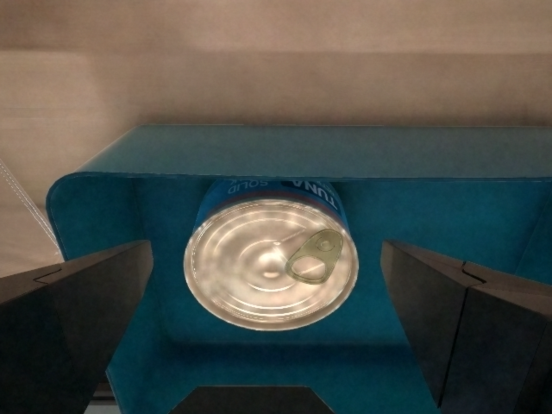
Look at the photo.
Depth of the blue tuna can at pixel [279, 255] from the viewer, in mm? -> 198 mm or so.
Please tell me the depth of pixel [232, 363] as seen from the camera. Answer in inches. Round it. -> It's about 11 in away.
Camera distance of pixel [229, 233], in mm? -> Roughly 190 mm.
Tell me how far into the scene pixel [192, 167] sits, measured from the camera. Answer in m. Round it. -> About 0.15 m.
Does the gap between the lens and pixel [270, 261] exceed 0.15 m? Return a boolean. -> True
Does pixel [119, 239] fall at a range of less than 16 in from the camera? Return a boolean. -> True
